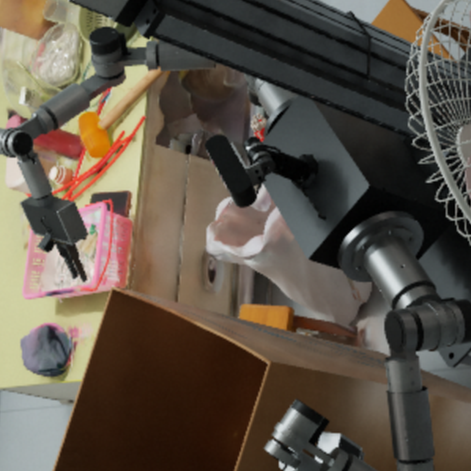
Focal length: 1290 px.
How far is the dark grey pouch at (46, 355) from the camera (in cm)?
328.6
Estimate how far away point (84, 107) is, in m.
2.641
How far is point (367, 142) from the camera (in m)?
2.361
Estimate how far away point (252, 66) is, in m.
2.042
